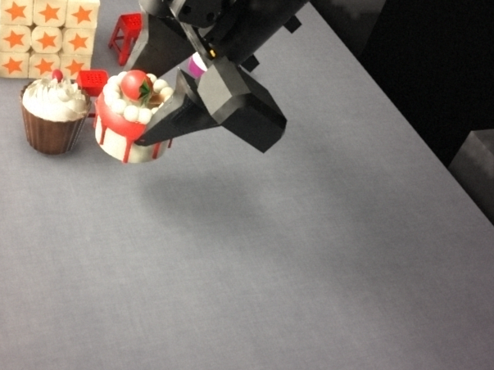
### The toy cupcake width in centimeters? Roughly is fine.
6cm

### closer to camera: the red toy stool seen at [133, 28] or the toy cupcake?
The toy cupcake

